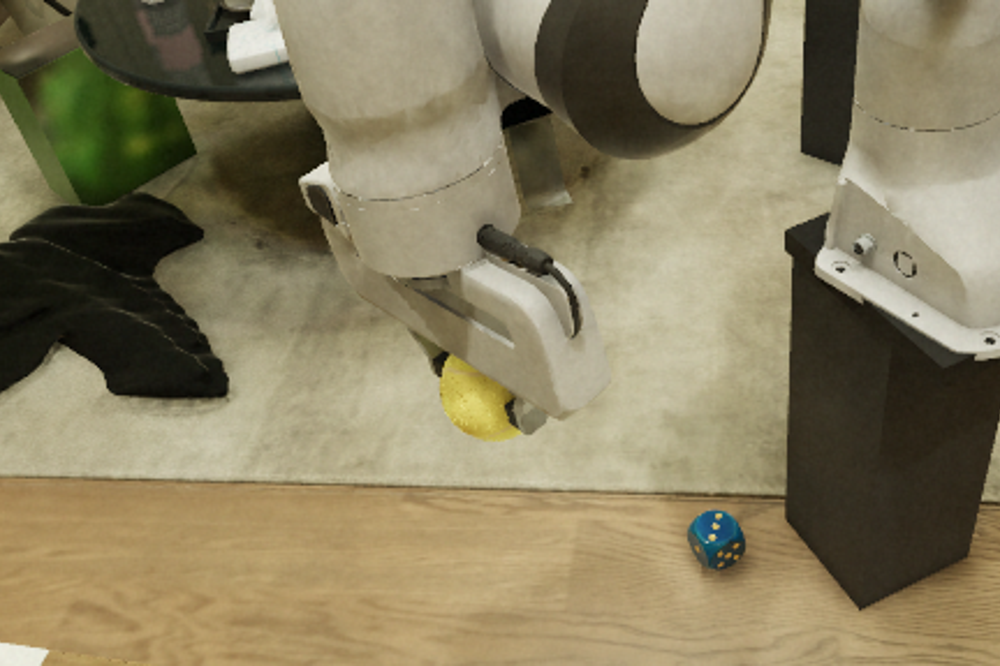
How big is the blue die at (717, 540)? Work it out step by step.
Real size ≈ 6.6 cm
Opposite edges: (703, 513), (730, 566)
Size in the image = √((730 - 703)² + (566 - 513)²) = 59 px
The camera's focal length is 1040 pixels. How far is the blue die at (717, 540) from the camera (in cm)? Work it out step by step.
Depth = focal length × real size / size in the image = 1040 × 6.6 / 59 = 116.3 cm
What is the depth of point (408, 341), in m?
1.552
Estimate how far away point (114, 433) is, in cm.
151.1
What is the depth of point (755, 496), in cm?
124.8
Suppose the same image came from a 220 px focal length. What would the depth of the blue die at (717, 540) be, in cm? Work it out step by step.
Depth = focal length × real size / size in the image = 220 × 6.6 / 59 = 24.6 cm
